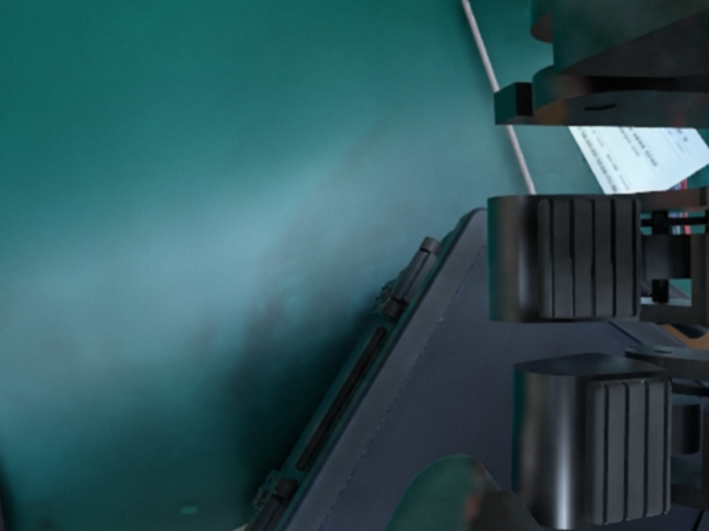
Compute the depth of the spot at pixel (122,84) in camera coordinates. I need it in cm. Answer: 29.1
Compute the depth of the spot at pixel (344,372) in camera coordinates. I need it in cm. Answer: 28.0
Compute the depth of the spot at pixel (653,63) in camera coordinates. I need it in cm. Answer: 4.5
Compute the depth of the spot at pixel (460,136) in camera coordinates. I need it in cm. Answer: 32.8
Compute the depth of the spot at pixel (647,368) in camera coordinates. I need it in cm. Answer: 9.3
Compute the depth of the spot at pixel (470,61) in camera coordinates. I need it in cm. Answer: 33.6
